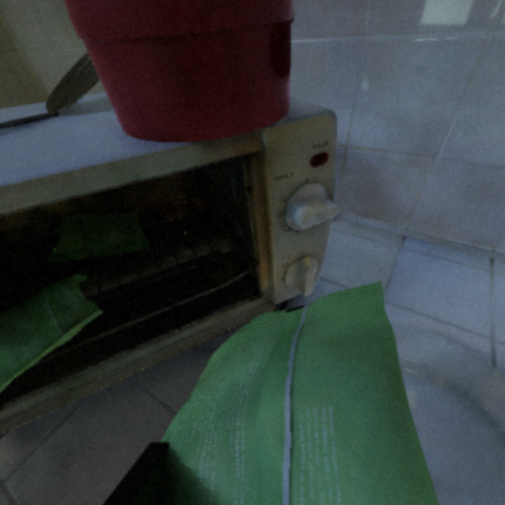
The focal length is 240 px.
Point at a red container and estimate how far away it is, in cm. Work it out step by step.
Pixel: (190, 73)
Edge pixels: (92, 62), (294, 15)
Apparent size = √((294 - 92)² + (62 - 15)²) = 207 px
Actual size ≈ 10.7 cm
Depth = focal length × actual size / apparent size = 240 × 10.7 / 207 = 12.4 cm
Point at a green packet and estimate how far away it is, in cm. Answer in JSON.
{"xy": [47, 316], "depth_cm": 19.5}
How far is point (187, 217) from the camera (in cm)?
38.0
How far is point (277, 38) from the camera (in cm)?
12.6
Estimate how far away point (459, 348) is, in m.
0.226
